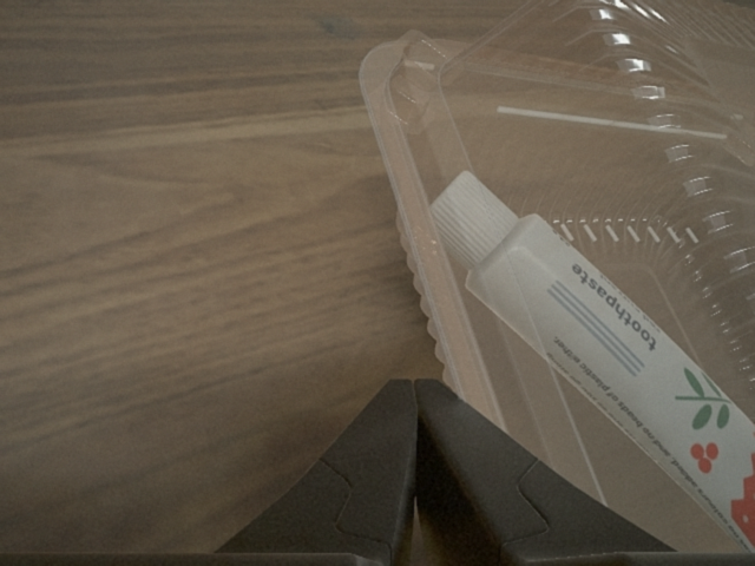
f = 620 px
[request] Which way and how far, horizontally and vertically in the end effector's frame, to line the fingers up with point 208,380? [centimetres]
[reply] 4.8 left / 1.7 down
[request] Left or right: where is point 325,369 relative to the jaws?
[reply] left
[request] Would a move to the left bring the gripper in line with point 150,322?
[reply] Yes.
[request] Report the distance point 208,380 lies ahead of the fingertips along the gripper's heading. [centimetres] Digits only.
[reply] 4.2
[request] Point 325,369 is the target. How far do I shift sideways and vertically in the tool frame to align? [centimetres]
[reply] 2.0 left / 2.1 down
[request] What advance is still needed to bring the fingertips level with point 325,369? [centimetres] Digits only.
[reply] 5.5
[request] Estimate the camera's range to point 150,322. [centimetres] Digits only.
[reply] 15.6
